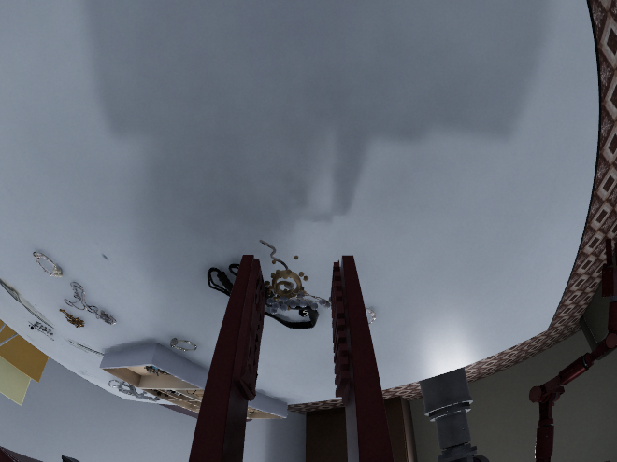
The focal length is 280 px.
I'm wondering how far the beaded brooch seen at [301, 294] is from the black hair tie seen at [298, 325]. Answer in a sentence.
The distance is about 8.4 cm.

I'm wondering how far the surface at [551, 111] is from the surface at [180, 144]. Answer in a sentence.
The distance is about 15.8 cm.

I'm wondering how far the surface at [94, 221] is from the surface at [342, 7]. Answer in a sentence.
The distance is about 15.7 cm.

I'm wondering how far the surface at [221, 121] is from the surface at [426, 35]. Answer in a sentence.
The distance is about 7.8 cm.

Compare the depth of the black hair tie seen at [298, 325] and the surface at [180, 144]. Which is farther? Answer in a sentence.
I'd go with the black hair tie seen at [298, 325].

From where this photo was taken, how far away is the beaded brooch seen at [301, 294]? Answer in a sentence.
Its depth is about 10.1 cm.

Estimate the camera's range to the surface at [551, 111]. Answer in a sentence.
The camera is 7.9 cm from the surface at [551, 111].

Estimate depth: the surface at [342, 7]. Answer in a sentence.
That's 6.5 cm.

